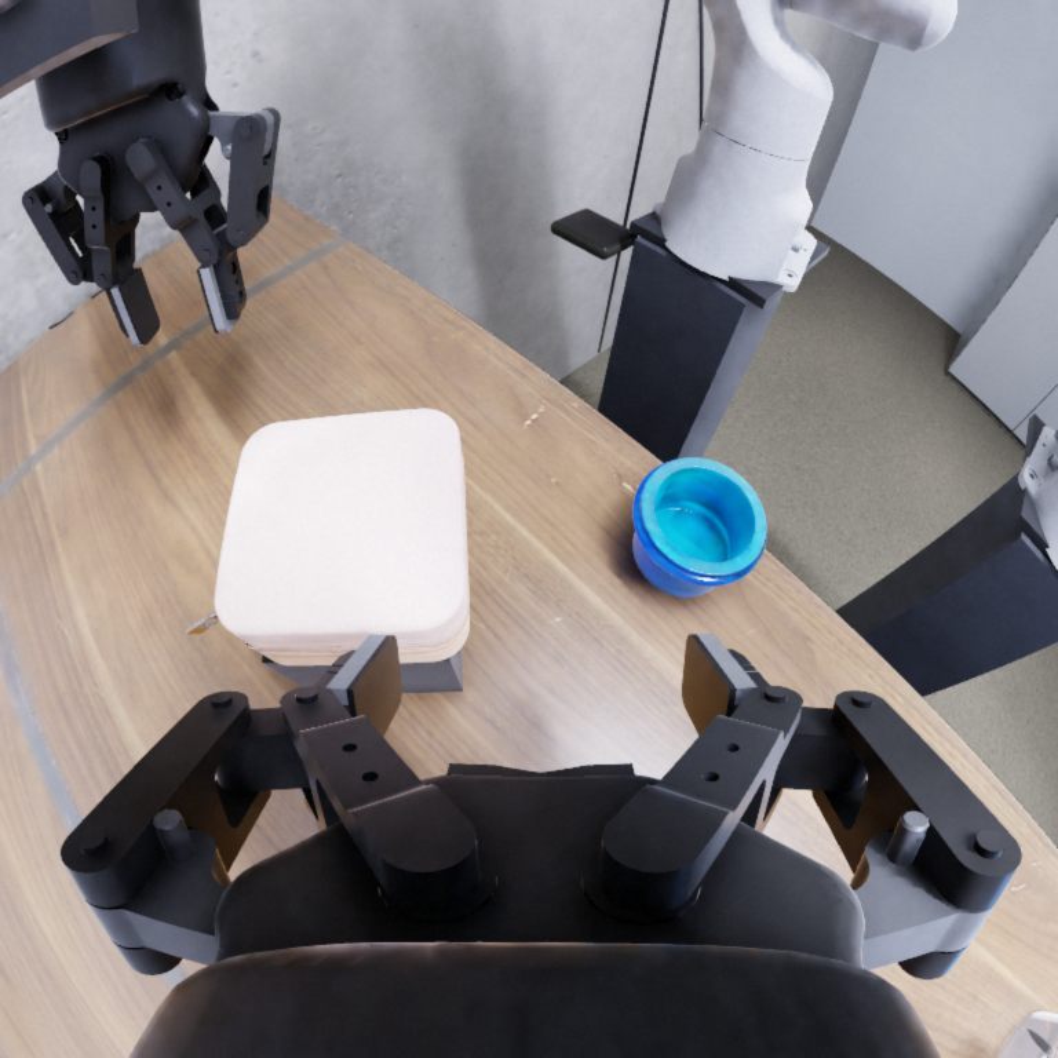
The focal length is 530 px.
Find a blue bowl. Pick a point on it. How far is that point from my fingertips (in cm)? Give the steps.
Where the fingertips would meet: at (541, 662), depth ≈ 15.0 cm
Blue bowl: at (679, 554), depth ≈ 27.4 cm
Ahead = object depth − fingertip depth = 27.4 − 15.0 = 12.4 cm
Right of the fingertips ≈ 7.6 cm
Down from the fingertips ≈ -2.5 cm
Distance = √(ahead² + right² + down²) = √(12.4² + 7.6² + (-2.5)²) = 14.8 cm
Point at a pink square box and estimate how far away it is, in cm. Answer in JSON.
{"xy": [374, 540], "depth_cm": 18.9}
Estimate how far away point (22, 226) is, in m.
0.329
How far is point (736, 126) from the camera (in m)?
0.345
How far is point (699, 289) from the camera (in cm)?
49.3
